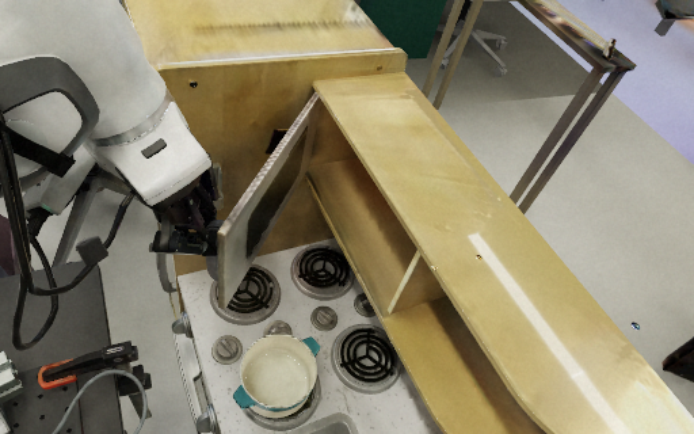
Guess how far the spot at x=264, y=134 is from the lens.
(A) 29.5 inches (B) 10.5 inches (C) 17.6 inches
(A) 29.5 inches
Tell me the distance from the viewpoint to the microwave door seen at x=243, y=229.
(A) 96.9 inches (B) 22.6 inches (C) 46.8 inches (D) 10.9 inches
(B) 22.6 inches
Depth estimate for the spot at x=494, y=357, please.
(A) 18.1 inches (B) 29.9 inches
(A) 18.1 inches
what is distance of the spot at x=468, y=278 to the camera
(A) 36.6 inches (B) 11.3 inches (C) 20.4 inches
(C) 20.4 inches
Depth of the spot at x=552, y=197 from the viewer?
(A) 87.1 inches (B) 164.5 inches (C) 310.7 inches (D) 586.6 inches
(A) 87.1 inches
Which is closest to the camera between the spot at x=422, y=375 and the spot at x=571, y=267?
(A) the spot at x=571, y=267 (B) the spot at x=422, y=375
(B) the spot at x=422, y=375
